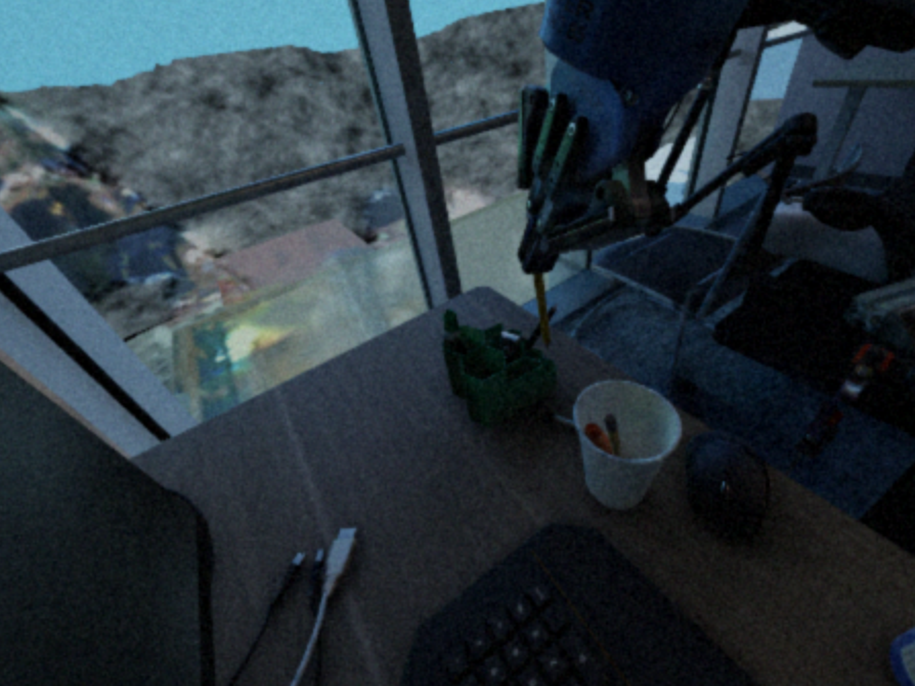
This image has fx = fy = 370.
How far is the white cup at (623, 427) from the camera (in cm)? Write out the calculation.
Physical size ≈ 11.5 cm
Edges: (586, 482), (649, 389)
Apparent size = √((649 - 586)² + (482 - 389)²) = 112 px
Distance = focal length · physical size / apparent size = 370 · 11.5 / 112 = 38.0 cm
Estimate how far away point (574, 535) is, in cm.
33.4
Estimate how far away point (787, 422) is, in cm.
121.2
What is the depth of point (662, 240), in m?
1.454
